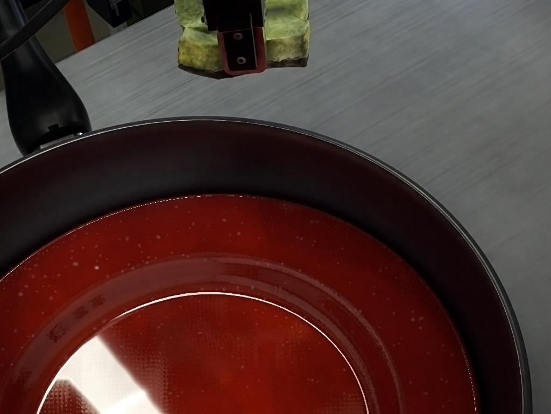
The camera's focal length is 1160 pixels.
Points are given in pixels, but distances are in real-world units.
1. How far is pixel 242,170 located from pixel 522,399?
0.201 m
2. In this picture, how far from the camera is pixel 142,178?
0.613 m
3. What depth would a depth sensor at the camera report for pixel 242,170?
0.609 m
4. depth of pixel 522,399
0.482 m
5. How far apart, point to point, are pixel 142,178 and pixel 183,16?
0.095 m
